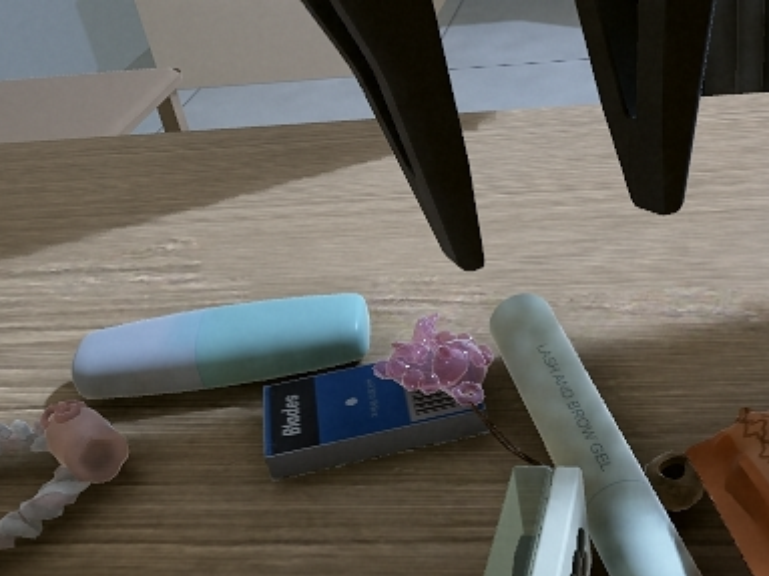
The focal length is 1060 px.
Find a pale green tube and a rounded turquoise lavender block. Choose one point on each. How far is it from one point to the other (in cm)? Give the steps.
Pale green tube: at (529, 322), depth ~ 24.9 cm
Rounded turquoise lavender block: at (310, 332), depth ~ 26.3 cm
Difference across the image ~ 5.4 cm
Depth difference = 26.3 - 24.9 = 1.4 cm
Total distance = sqrt(difference across the image**2 + depth difference**2) = sqrt(5.4**2 + 1.4**2) = 5.6 cm
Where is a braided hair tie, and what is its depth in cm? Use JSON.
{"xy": [85, 446], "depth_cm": 23.6}
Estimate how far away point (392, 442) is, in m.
0.239
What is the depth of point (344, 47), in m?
0.158
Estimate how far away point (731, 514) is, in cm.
18.1
